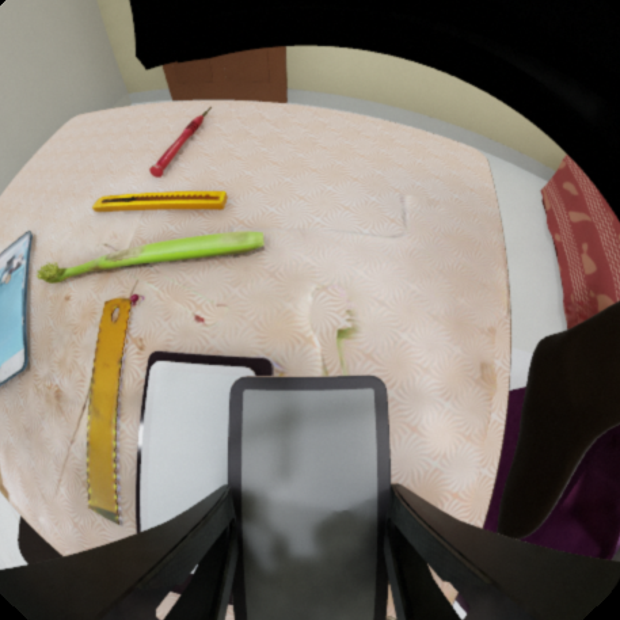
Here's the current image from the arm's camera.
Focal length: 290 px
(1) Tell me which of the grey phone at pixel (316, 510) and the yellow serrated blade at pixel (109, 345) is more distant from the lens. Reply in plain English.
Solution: Depth comparison of the grey phone at pixel (316, 510) and the yellow serrated blade at pixel (109, 345): the farther is the yellow serrated blade.
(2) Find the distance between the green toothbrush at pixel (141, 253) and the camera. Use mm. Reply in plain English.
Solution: The distance between the lens and the green toothbrush at pixel (141, 253) is 169mm.
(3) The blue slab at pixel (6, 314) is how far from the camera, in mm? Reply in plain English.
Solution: The blue slab at pixel (6, 314) sits 158mm from the camera.
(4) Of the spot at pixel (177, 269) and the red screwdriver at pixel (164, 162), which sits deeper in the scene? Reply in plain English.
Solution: Between the spot at pixel (177, 269) and the red screwdriver at pixel (164, 162), the greater distance from the camera belongs to the red screwdriver at pixel (164, 162).
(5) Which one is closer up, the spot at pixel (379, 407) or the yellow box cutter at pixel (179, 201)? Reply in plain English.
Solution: Checking the spot at pixel (379, 407) against the yellow box cutter at pixel (179, 201), the one with less depth is the spot at pixel (379, 407).
